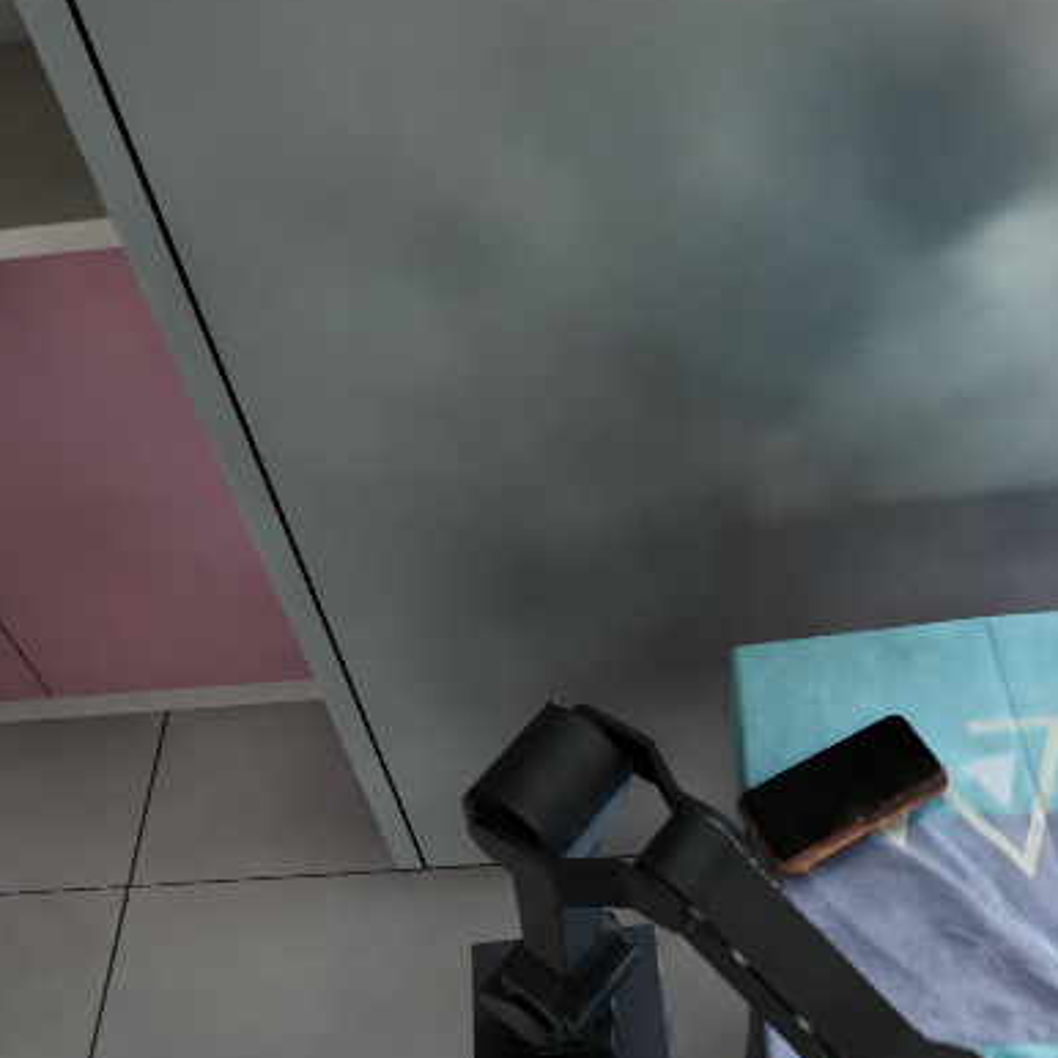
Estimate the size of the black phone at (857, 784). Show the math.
Real size ≈ 15.7 cm
Edges: (757, 842), (926, 745)
Size in the image = √((926 - 757)² + (842 - 745)²) = 195 px
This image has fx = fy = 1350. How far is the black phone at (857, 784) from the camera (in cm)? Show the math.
Depth = focal length · real size / size in the image = 1350 · 15.7 / 195 = 108.7 cm
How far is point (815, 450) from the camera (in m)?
1.240
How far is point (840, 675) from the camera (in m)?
1.144
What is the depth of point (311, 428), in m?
1.220
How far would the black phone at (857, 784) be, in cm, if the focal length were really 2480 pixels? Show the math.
Depth = focal length · real size / size in the image = 2480 · 15.7 / 195 = 199.7 cm
